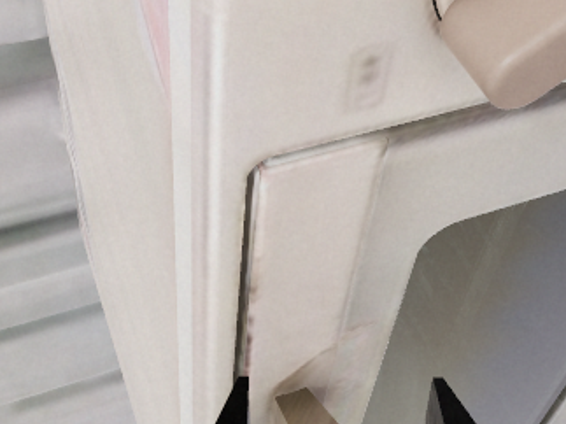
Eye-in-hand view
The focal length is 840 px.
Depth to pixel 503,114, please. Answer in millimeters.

approx. 151 millimetres

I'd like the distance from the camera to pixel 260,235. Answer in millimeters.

approx. 149 millimetres

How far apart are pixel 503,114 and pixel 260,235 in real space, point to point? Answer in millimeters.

approx. 49 millimetres

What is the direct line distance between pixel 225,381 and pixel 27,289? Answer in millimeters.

approx. 501 millimetres

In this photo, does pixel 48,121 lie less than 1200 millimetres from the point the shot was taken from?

yep

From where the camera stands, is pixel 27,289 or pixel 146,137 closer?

pixel 146,137

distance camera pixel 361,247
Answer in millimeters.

approx. 166 millimetres

